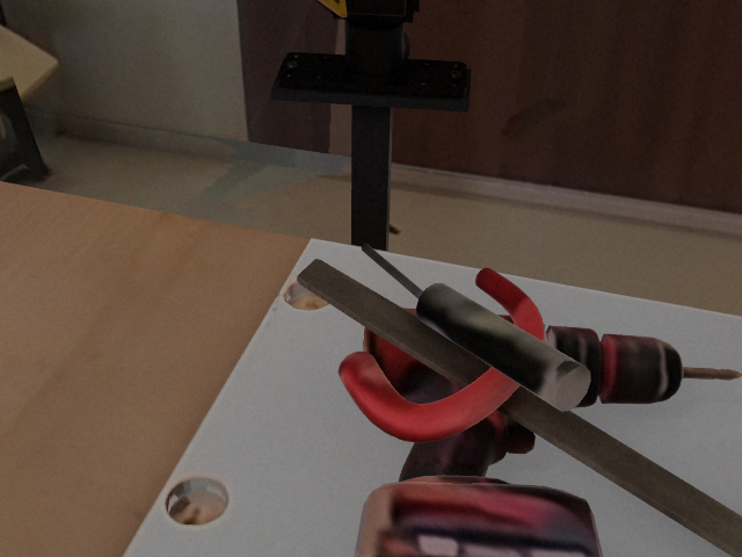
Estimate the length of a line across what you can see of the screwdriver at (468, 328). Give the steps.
Physical span ≈ 2.7 cm
Edges: (458, 345), (482, 306)
Apparent span = √((482 - 458)² + (345 - 306)²) = 46 px
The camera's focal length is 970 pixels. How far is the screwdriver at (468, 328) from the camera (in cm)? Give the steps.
Depth = focal length · physical span / apparent span = 970 · 2.7 / 46 = 56.9 cm
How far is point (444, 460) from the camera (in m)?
0.53
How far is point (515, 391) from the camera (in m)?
0.57
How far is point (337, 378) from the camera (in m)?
0.65
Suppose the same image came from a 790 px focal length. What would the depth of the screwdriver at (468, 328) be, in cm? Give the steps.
Depth = focal length · physical span / apparent span = 790 · 2.7 / 46 = 46.4 cm
